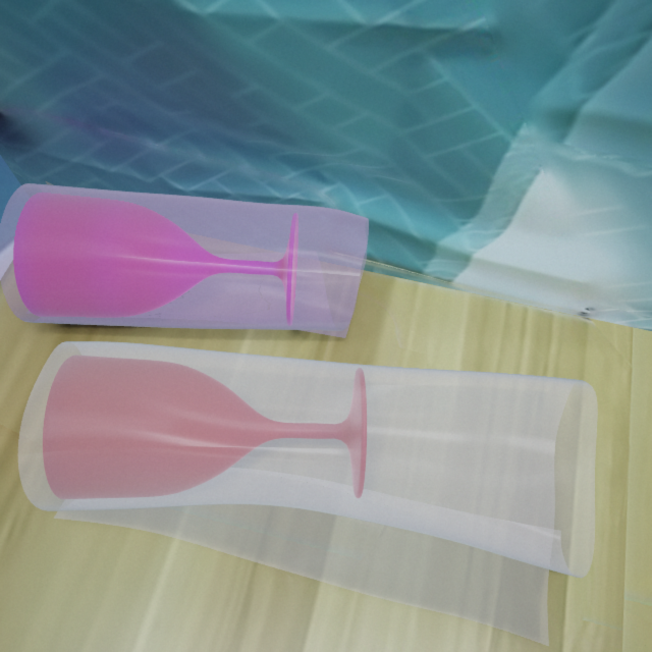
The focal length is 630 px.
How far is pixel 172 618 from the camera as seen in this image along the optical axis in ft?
1.174

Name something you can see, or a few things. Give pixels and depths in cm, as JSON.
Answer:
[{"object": "translucent purple plastic wrap", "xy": [199, 238], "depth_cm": 37.9}, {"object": "translucent whitish plastic wrap", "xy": [437, 527], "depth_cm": 33.5}]

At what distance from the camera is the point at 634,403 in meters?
0.424

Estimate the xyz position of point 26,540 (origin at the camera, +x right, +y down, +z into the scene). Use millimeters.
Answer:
(-180, 129, 376)

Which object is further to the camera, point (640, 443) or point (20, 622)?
point (640, 443)

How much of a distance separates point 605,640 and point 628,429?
0.132m

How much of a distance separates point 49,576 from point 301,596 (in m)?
0.148

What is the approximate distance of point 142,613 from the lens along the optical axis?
1.177ft

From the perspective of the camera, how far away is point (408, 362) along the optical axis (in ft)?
1.428

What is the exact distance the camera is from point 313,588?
36.7cm

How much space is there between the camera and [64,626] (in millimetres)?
355

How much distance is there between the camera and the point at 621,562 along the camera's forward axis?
37.6 centimetres

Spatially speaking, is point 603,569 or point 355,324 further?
point 355,324

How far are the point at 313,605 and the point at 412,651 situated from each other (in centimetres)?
6.1

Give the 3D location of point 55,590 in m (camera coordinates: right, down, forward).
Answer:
(-0.157, 0.154, 0.364)

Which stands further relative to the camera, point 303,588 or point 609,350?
point 609,350

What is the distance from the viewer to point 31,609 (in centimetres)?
35.9

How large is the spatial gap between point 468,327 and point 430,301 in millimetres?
33
